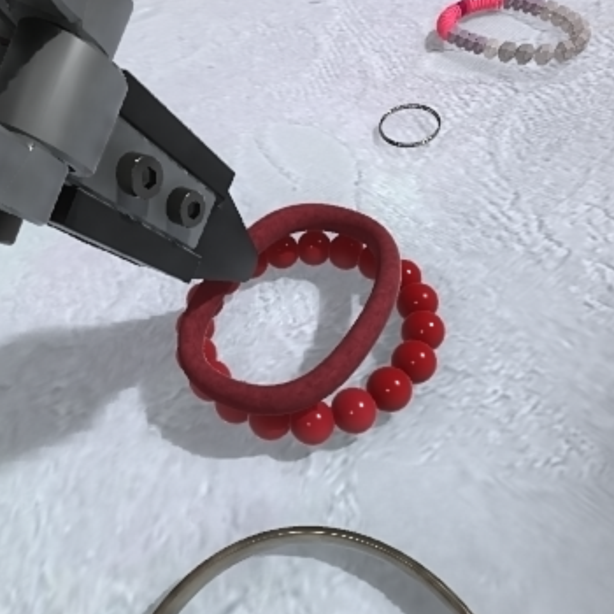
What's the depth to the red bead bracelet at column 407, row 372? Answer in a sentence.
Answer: The red bead bracelet at column 407, row 372 appears at a camera distance of 4.0 in.
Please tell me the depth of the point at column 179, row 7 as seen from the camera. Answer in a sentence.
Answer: The distance from the camera to the point at column 179, row 7 is 11.0 in.
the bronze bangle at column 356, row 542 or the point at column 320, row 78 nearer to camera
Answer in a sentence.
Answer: Between the bronze bangle at column 356, row 542 and the point at column 320, row 78, the lens is nearest to the bronze bangle at column 356, row 542.
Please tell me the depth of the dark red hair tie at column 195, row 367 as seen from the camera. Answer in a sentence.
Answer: The dark red hair tie at column 195, row 367 sits 3.8 in from the camera.
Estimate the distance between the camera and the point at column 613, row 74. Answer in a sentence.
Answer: The depth of the point at column 613, row 74 is 7.2 in.
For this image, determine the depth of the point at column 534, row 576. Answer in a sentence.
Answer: The distance from the camera to the point at column 534, row 576 is 3.2 in.
